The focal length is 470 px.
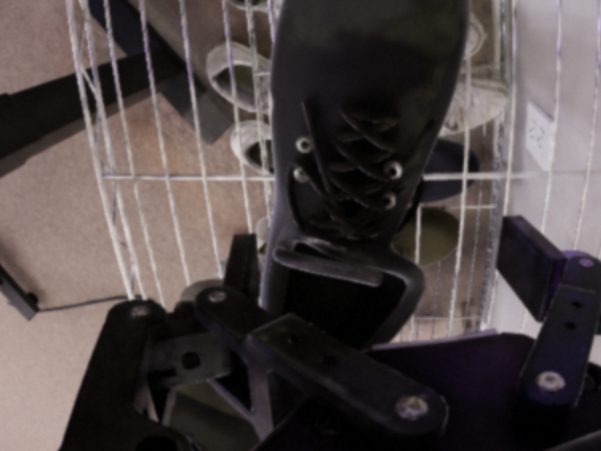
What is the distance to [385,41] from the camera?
18.9 centimetres

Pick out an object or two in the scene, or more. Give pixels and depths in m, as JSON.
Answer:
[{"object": "black shoe", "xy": [378, 139], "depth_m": 0.195}]

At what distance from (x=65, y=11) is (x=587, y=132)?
101.1 cm

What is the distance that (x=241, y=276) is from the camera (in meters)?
0.127

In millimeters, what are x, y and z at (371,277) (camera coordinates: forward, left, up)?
(218, -33, -25)

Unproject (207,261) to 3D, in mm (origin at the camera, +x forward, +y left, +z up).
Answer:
(1109, 221, -90)

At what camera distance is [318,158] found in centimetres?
20.8

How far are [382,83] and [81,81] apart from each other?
23.6 cm

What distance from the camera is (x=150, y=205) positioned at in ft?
3.488

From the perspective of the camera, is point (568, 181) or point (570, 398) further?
point (568, 181)

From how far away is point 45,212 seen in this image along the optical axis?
1.154 meters

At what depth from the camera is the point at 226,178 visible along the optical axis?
1.078ft

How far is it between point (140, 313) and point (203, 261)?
3.370 ft

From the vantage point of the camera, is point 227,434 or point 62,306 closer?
point 227,434

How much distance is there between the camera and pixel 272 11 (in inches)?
10.40

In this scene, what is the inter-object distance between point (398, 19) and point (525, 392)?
163 mm

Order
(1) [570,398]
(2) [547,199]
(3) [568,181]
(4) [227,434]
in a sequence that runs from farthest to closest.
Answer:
(3) [568,181]
(4) [227,434]
(2) [547,199]
(1) [570,398]

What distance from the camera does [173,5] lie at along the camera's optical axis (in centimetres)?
82.6
